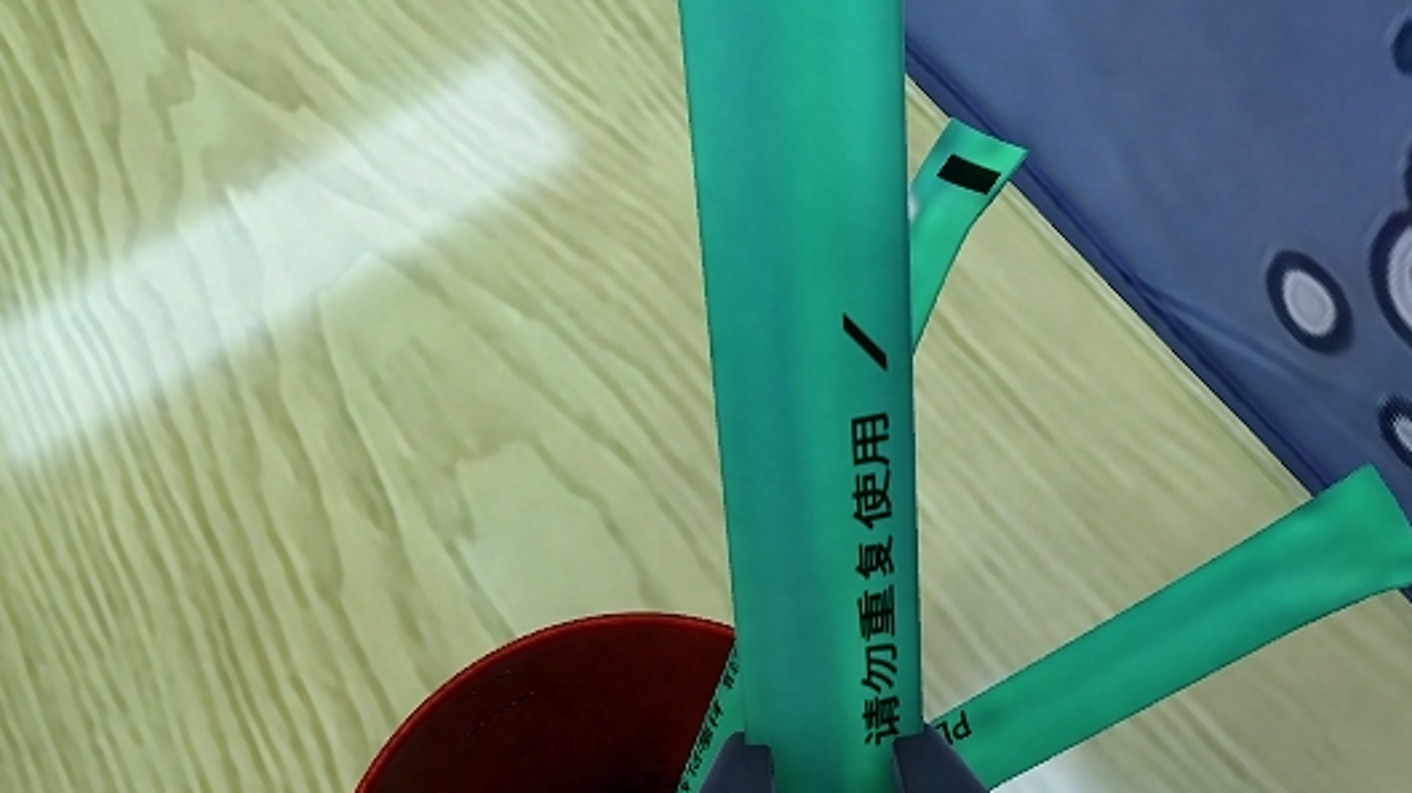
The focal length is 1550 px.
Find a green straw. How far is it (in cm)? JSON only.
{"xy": [804, 468], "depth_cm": 9.7}
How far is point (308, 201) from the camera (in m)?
0.45
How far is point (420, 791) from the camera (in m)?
0.27
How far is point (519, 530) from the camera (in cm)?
39.1
